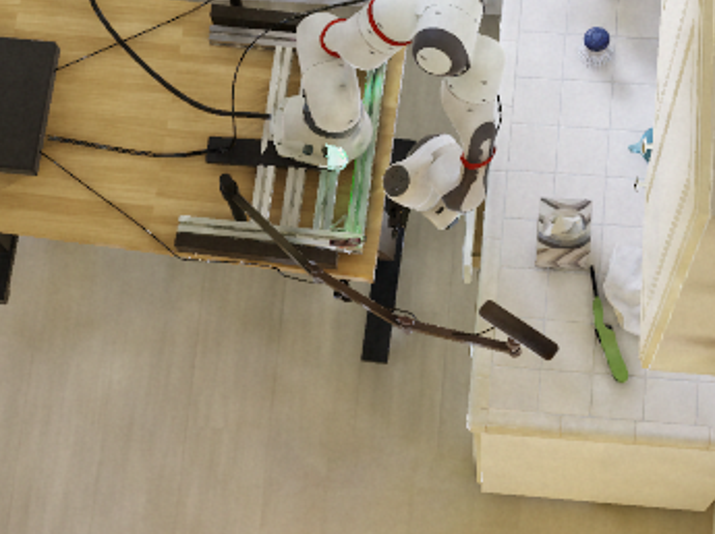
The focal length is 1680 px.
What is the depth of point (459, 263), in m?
4.64
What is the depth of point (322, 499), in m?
4.50
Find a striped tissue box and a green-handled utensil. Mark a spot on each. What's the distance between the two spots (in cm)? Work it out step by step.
Striped tissue box: at (564, 241), depth ≈ 352.4 cm
Green-handled utensil: at (618, 371), depth ≈ 355.6 cm
Gap in the image plane ≈ 29.9 cm
Depth gap = 355.6 − 352.4 = 3.2 cm
Distance = √(gap in the image plane² + depth gap²) = √(29.9² + 3.2²) = 30.1 cm
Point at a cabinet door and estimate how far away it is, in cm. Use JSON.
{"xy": [691, 129], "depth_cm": 234.7}
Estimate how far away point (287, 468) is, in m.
4.53
